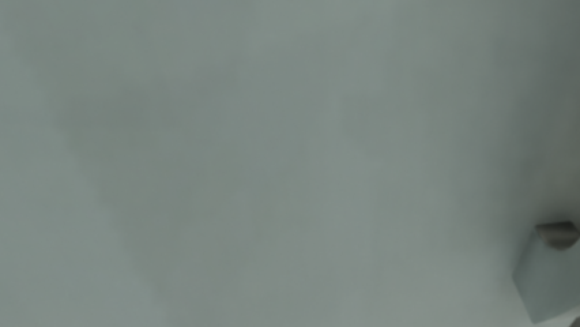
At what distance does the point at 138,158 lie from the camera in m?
0.096

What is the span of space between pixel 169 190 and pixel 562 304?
9.7cm

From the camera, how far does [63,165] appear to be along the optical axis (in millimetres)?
96

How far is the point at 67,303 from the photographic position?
5.10 inches

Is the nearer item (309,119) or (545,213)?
(309,119)

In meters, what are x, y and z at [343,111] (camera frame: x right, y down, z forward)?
(0.011, -0.010, 0.090)

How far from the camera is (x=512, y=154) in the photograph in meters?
0.100

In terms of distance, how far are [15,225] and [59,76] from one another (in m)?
0.041

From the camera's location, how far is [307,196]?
106 millimetres

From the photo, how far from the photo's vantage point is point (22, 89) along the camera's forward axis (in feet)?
0.276

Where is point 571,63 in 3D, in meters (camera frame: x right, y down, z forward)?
(0.054, -0.019, 0.084)

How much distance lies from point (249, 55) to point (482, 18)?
0.040 meters

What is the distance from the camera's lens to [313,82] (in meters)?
0.085

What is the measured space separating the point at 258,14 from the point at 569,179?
8.5 cm

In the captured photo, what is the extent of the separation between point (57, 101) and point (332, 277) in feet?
0.261

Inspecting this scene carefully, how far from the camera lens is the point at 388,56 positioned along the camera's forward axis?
0.268ft

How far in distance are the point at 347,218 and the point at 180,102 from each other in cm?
4.8

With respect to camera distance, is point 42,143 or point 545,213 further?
point 545,213

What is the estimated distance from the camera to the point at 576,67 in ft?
0.277

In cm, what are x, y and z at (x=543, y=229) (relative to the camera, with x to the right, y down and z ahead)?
(6.9, 1.8, 11.9)
